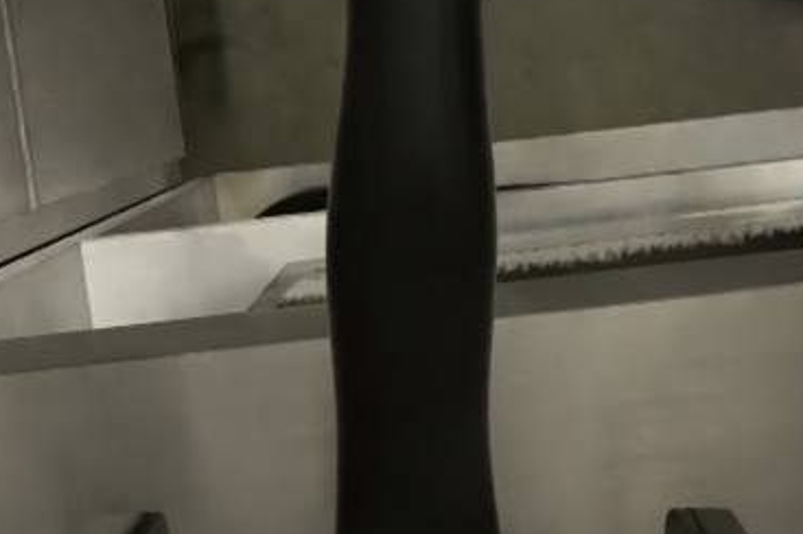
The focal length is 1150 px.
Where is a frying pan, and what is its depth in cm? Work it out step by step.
Position in the image: (427, 108)
Opposite edges: (328, 186), (496, 183)
Apparent size = sqrt((496 - 328)**2 + (186 - 183)**2) = 168 px
Actual size ~ 2.4 cm
Depth = focal length * actual size / apparent size = 1150 * 2.4 / 168 = 16.4 cm
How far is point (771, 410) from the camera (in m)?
0.253
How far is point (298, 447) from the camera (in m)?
0.255
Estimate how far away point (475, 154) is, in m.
0.160
